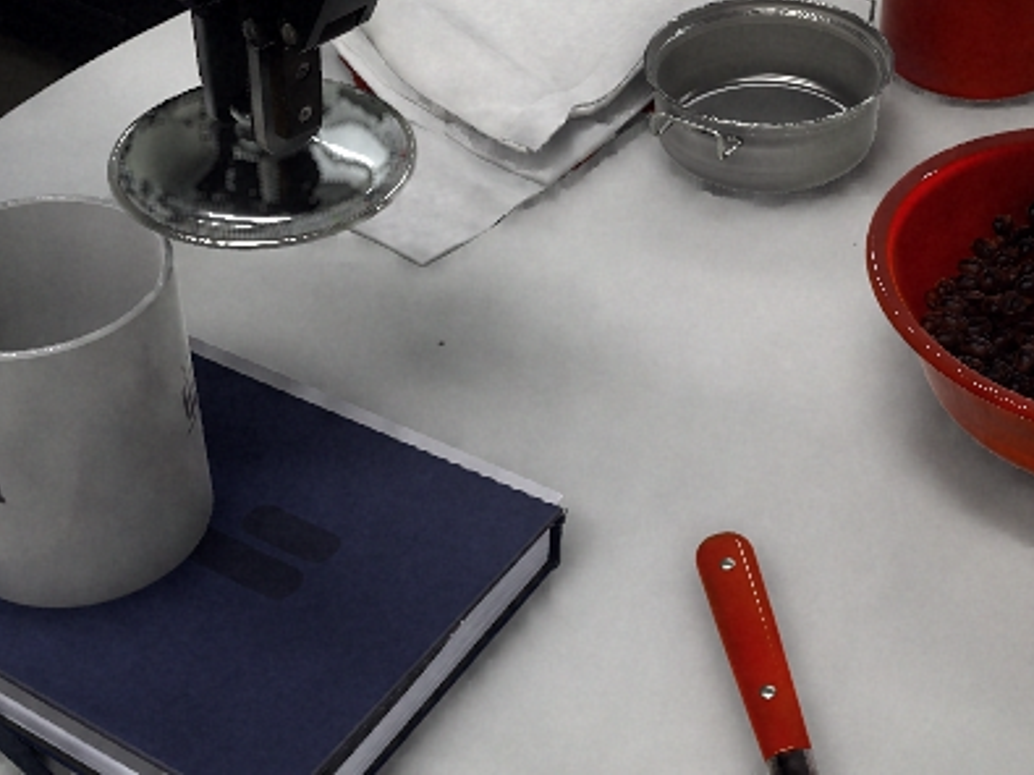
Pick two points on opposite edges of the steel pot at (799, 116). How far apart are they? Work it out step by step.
Real span: about 9.7 cm
Edges: (652, 119), (894, 64)
Apparent span = sqrt((894 - 652)^2 + (119 - 64)^2) = 248 px
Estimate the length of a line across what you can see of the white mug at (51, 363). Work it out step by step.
Real span: about 12.3 cm
Edges: (10, 200), (110, 599)
Apparent span = sqrt((110 - 10)^2 + (599 - 200)^2) = 411 px
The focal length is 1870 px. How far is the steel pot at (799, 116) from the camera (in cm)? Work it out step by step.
Distance = focal length * real span / apparent span = 1870 * 9.7 / 248 = 73.1 cm
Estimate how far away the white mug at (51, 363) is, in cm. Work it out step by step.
Distance = focal length * real span / apparent span = 1870 * 12.3 / 411 = 56.0 cm
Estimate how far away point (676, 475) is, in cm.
62.3
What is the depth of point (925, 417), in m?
0.637
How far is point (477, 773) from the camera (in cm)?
53.4
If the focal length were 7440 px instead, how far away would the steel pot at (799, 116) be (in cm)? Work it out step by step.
Distance = focal length * real span / apparent span = 7440 * 9.7 / 248 = 291.0 cm
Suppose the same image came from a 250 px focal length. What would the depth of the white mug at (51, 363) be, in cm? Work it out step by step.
Distance = focal length * real span / apparent span = 250 * 12.3 / 411 = 7.5 cm
